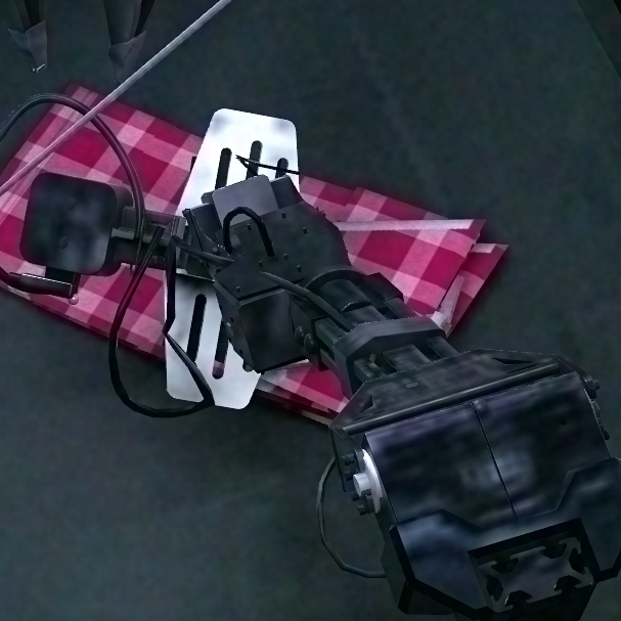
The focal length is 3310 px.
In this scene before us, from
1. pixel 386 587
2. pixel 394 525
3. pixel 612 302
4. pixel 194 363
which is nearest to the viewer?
pixel 394 525

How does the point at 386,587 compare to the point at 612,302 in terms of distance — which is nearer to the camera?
the point at 386,587

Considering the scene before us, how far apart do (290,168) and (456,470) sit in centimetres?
43.9

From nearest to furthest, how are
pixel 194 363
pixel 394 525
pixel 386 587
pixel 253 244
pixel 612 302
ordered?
pixel 394 525, pixel 253 244, pixel 194 363, pixel 386 587, pixel 612 302

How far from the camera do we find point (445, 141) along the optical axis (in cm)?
201.0

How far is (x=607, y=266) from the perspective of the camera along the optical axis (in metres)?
1.952

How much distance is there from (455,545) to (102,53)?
846 millimetres

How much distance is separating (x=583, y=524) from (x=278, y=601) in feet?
1.833

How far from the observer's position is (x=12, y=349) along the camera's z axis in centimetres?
191.7

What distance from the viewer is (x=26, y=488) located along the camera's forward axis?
185.8 centimetres

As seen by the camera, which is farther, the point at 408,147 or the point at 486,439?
the point at 408,147

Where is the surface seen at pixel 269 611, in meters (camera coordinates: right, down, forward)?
(-0.022, 0.164, 1.809)

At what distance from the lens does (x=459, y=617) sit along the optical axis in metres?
1.308

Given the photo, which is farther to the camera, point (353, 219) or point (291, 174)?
point (353, 219)

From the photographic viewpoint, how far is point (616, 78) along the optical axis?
2040 mm

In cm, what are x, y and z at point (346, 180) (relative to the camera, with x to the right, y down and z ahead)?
(2.2, -7.8, 199.2)

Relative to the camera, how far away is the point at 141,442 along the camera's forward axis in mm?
1877

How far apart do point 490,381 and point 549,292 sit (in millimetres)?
614

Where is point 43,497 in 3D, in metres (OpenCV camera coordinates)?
(-0.150, 0.105, 1.854)

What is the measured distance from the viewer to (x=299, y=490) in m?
1.857

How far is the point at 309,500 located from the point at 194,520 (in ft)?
0.214

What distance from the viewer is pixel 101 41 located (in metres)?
2.060

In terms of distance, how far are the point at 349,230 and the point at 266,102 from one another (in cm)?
13.0
